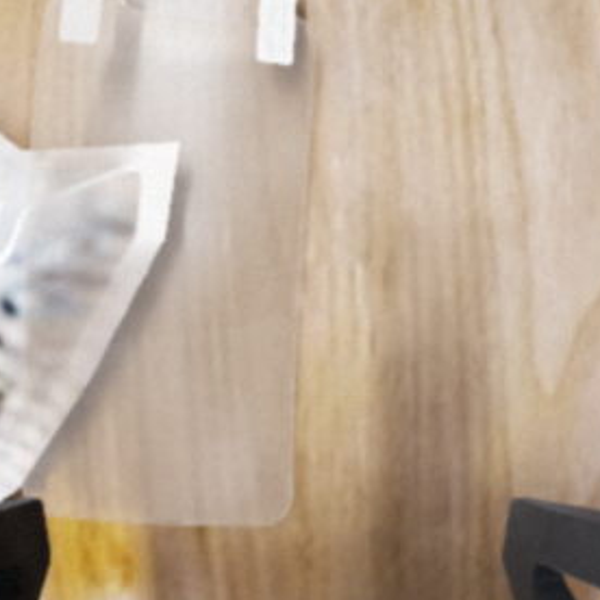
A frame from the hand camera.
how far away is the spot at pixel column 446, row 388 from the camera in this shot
6.7 inches

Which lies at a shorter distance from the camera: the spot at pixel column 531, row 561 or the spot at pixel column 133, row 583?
The spot at pixel column 531, row 561

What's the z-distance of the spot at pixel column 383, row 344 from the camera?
6.6 inches

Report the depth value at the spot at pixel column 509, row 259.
6.6 inches

